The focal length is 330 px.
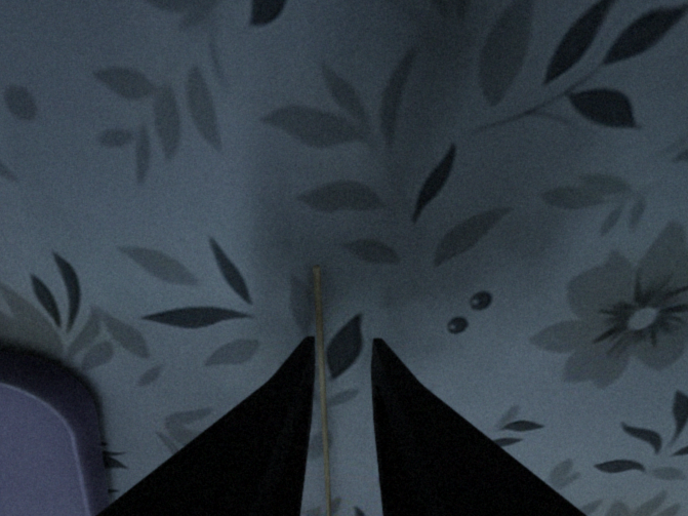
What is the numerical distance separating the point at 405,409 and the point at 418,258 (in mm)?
67

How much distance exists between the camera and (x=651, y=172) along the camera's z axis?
113 millimetres

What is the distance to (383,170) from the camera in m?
0.11

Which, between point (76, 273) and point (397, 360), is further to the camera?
point (76, 273)

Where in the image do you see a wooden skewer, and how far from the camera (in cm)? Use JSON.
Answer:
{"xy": [317, 296], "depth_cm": 12.9}

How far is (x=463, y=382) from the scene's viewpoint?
15.5cm

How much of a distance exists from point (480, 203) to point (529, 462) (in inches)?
5.95

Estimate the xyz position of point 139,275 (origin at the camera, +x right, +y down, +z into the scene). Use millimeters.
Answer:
(-80, 7, 127)

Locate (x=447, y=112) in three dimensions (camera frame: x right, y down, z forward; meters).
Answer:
(0.032, -0.045, 0.103)

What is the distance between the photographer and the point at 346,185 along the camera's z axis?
0.11m

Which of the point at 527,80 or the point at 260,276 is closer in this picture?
the point at 527,80

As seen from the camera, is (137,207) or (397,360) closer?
(397,360)

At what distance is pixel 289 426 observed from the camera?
0.07 m

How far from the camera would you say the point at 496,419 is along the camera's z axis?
0.17 meters

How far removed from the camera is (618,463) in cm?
18.3

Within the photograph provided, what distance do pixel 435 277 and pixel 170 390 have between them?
13.1 cm

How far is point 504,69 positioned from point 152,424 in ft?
0.69

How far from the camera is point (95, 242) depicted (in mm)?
120
